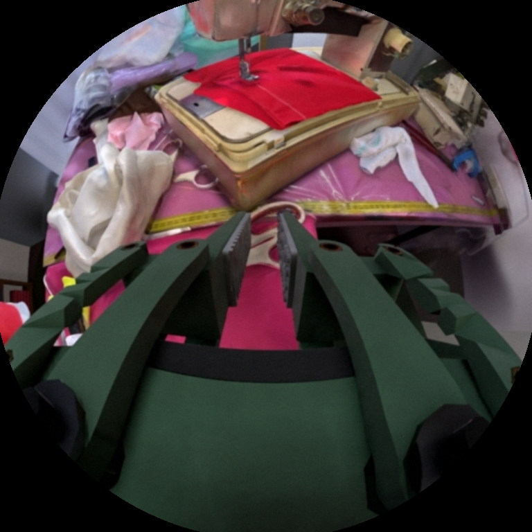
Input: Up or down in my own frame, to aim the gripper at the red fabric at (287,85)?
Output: up
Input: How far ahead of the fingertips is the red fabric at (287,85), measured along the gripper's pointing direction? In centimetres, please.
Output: 11 centimetres
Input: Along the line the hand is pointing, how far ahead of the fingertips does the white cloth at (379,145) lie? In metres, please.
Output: 0.15 metres
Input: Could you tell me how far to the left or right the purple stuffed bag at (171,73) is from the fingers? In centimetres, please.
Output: left: 19 centimetres
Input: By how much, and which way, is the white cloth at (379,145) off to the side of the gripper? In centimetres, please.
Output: right: 17 centimetres
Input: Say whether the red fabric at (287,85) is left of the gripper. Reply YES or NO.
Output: NO
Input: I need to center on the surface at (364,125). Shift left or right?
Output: right
